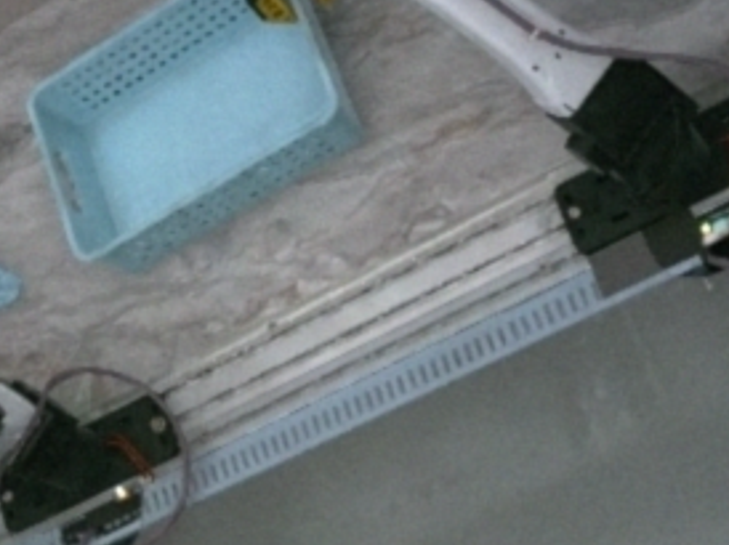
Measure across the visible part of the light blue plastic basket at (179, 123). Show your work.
Real size ≈ 30.4 cm
Opposite edges: (53, 193), (323, 34)
Size in pixels = √((323 - 53)² + (193 - 34)²) = 313 px
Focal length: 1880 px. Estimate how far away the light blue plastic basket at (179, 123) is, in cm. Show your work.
Distance = focal length · real size / size in pixels = 1880 · 30.4 / 313 = 182.6 cm
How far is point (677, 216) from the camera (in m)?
1.569
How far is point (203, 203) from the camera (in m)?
1.755
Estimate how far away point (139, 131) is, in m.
1.888
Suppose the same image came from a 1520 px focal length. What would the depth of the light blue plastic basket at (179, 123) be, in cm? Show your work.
Distance = focal length · real size / size in pixels = 1520 · 30.4 / 313 = 147.6 cm
